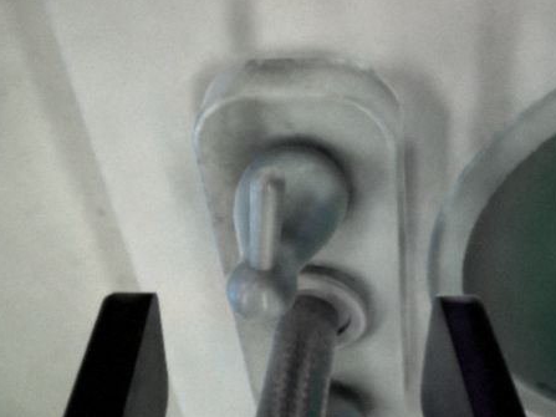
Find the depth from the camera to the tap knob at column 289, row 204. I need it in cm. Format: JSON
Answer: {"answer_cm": 17.1}
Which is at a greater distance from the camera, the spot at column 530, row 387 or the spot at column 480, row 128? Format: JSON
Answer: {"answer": "spot at column 530, row 387"}
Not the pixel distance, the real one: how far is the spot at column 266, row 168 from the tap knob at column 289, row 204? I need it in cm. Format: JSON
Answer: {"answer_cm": 2.8}
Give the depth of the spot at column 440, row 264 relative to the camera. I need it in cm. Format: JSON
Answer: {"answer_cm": 22.5}
